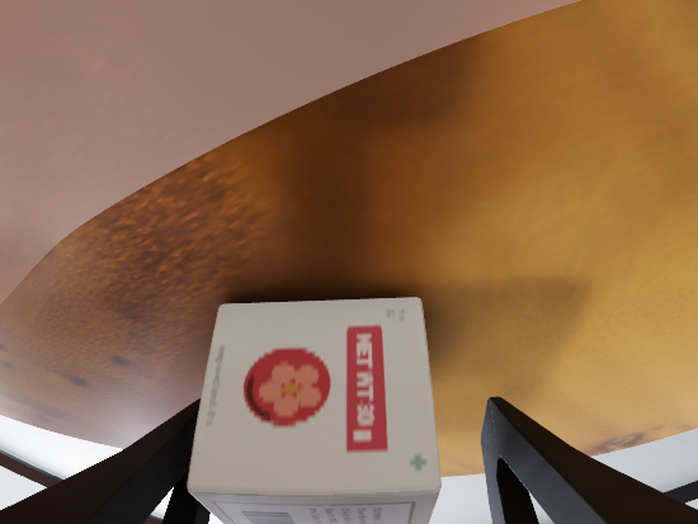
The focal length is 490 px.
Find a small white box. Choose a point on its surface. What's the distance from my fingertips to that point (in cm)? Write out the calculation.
Where the fingertips would meet: pixel (349, 420), depth ≈ 11.4 cm
Small white box: pixel (281, 395), depth ≈ 9.0 cm
Ahead = object depth - fingertip depth = 9.0 - 11.4 = -2.4 cm
Right of the fingertips ≈ -1.3 cm
Down from the fingertips ≈ -1.1 cm
Distance = sqrt(ahead^2 + right^2 + down^2) = sqrt((-2.4)^2 + (-1.3)^2 + (-1.1)^2) = 2.9 cm
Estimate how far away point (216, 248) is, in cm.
9.4
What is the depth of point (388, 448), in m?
0.082
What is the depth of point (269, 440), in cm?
8.4
